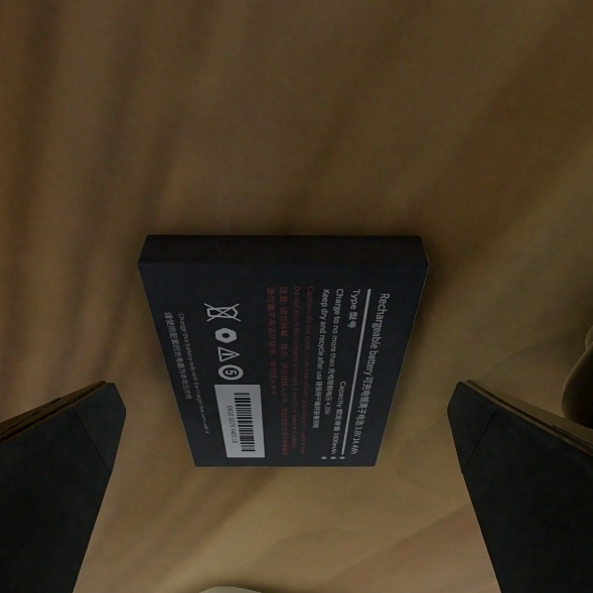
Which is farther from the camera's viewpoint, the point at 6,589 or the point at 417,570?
the point at 417,570

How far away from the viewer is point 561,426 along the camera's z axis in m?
0.070

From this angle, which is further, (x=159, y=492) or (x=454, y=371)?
(x=159, y=492)

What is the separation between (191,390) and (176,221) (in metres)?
0.040

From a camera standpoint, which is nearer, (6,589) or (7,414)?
(6,589)

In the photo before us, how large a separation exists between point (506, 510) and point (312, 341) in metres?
0.044

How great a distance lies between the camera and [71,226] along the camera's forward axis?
8.5 cm

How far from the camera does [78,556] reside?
0.086 metres

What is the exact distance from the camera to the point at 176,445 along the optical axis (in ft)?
0.459

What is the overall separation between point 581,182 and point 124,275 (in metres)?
0.082

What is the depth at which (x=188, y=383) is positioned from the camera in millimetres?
105

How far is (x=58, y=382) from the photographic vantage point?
0.118 meters

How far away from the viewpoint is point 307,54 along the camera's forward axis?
6.6 centimetres

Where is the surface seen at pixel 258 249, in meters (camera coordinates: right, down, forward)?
(-0.007, -0.008, 0.084)

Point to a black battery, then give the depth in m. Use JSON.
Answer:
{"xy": [244, 330], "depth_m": 0.093}

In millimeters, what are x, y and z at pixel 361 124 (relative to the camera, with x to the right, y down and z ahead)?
(10, -26, 73)

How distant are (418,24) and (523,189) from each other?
1.30 inches

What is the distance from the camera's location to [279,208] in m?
0.083
